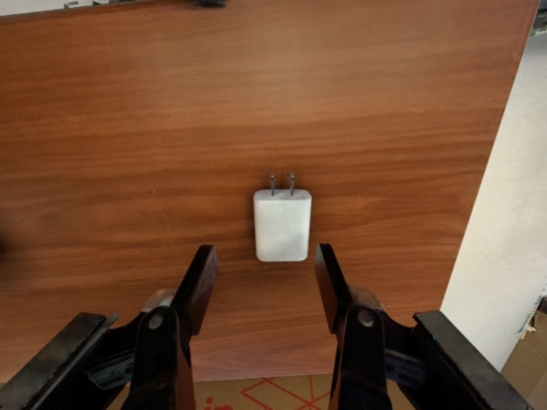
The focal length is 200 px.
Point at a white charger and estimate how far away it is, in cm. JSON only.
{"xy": [290, 217], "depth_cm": 12.8}
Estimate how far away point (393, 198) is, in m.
0.149
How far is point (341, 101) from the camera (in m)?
0.124
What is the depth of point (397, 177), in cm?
14.3
